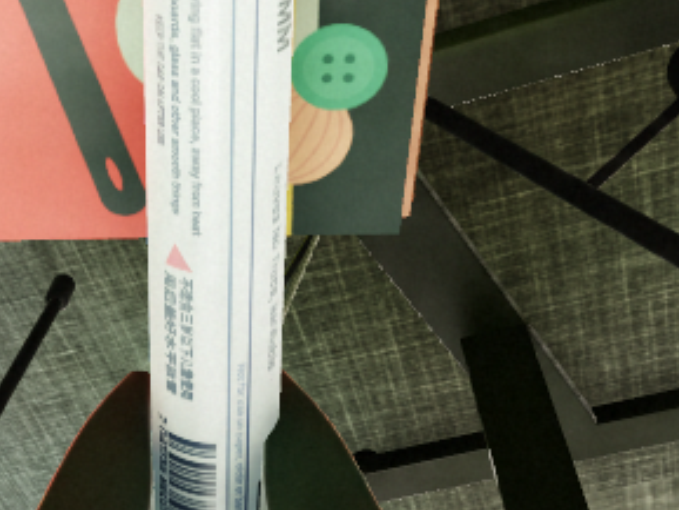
i need the depth for the point at (503, 250)
Roughly is fine.
Maybe 46 in.
I want the one farther from the camera, the point at (48, 501) or the point at (586, 341).
The point at (586, 341).
From the camera's point of view, how much farther is the point at (543, 297) than the marker at (212, 165)? Roughly is fine.
by 43 in
depth from camera for the point at (36, 74)
Roughly is fine.
The point at (36, 74) sits about 5 in away.
What's the camera depth reading for the point at (304, 177)? Roughly is fine.
That's 6 in.
What depth would a depth sensor at the camera report for the point at (414, 125)? Roughly is fine.
I'd say 6 in.
